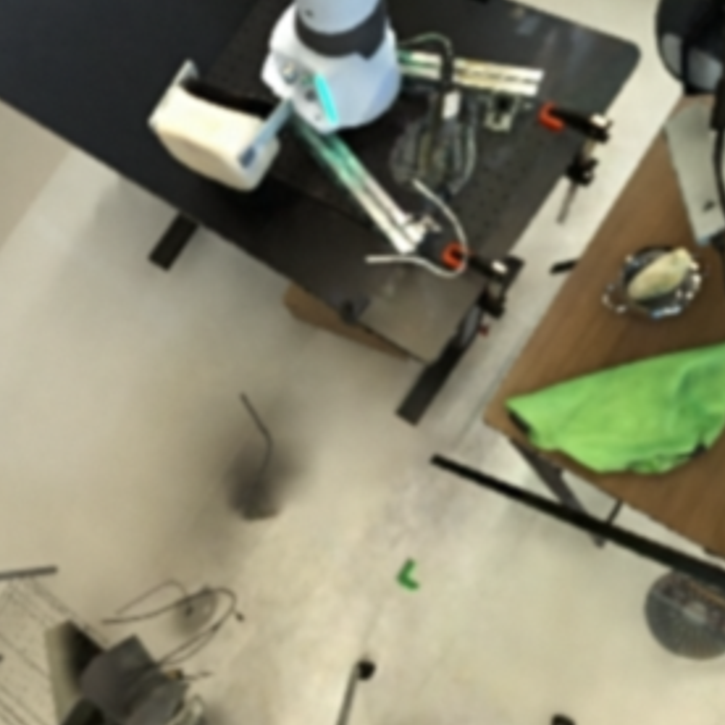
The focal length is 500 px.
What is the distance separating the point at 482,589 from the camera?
50.55 inches

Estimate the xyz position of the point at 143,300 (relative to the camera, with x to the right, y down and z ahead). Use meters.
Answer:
(-0.777, -0.170, 1.730)

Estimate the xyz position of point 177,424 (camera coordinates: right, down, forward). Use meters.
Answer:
(-0.619, 0.236, 1.564)

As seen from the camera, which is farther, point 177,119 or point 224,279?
point 224,279

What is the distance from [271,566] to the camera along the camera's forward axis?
137.6 cm

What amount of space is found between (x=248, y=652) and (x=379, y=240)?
1196mm

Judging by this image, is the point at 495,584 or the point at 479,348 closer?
the point at 495,584

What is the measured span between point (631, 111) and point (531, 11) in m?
0.926

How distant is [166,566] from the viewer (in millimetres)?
1416

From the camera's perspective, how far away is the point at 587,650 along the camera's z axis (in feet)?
3.950

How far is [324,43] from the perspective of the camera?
0.730 m

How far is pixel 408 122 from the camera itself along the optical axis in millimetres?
897

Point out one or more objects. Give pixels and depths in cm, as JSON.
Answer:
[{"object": "silver pot", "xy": [634, 269], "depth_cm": 78.2}, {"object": "headset", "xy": [198, 119], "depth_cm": 75.7}, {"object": "green cloth", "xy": [602, 405], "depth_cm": 72.2}]

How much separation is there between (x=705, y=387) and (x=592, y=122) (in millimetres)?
416

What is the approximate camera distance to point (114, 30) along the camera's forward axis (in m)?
1.075

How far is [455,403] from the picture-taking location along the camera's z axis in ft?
4.810

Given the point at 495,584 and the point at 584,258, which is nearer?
the point at 584,258

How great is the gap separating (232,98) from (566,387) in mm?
623
